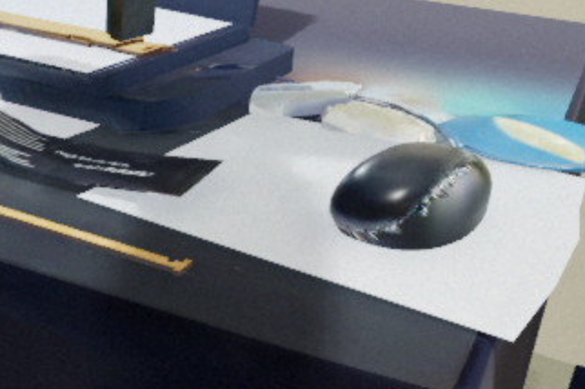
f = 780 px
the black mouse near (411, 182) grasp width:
3 inches
